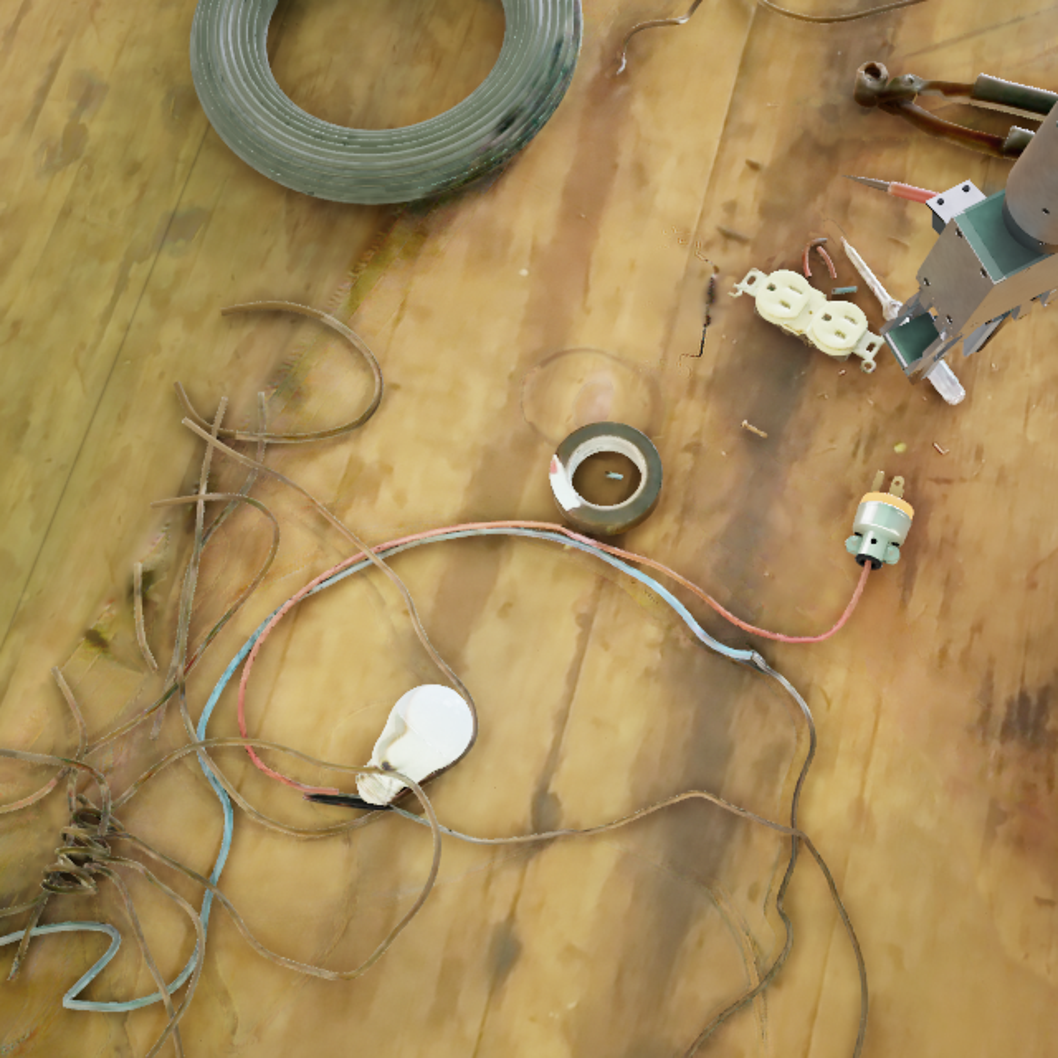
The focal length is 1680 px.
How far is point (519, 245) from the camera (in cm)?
108.9
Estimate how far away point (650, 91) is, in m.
1.125
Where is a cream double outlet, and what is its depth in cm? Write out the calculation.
Pixel: (835, 339)
Endpoints: (743, 278), (877, 351)
Size in pixels = sqrt((877 - 743)^2 + (351 - 278)^2) = 153 px
Physical size ≈ 9.5 cm
Depth = focal length * physical size / size in pixels = 1680 * 9.5 / 153 = 104.3 cm
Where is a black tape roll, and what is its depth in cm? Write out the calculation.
Pixel: (640, 511)
Endpoints: (606, 421), (606, 535)
Size in pixels = 535 - 421 = 114 px
Physical size ≈ 7.0 cm
Depth = focal length * physical size / size in pixels = 1680 * 7.0 / 114 = 103.2 cm
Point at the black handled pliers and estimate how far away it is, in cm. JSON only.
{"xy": [987, 90], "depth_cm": 108.6}
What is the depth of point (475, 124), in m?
1.084
